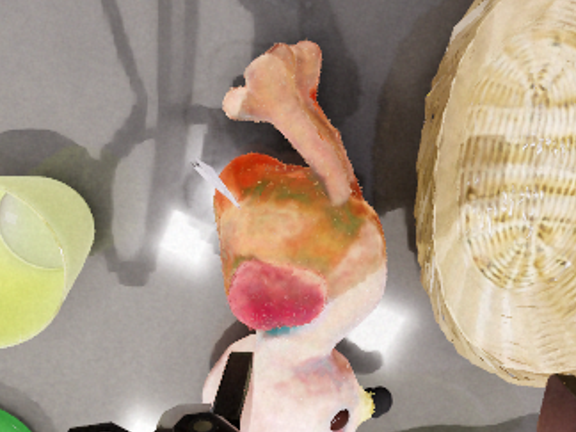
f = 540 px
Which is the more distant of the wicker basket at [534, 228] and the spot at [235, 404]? wicker basket at [534, 228]
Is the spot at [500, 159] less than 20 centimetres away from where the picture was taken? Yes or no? No.
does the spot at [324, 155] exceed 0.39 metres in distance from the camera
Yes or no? No.
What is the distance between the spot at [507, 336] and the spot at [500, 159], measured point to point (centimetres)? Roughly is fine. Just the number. 10
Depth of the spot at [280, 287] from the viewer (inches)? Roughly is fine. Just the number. 10
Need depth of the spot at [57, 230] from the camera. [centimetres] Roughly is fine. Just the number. 24
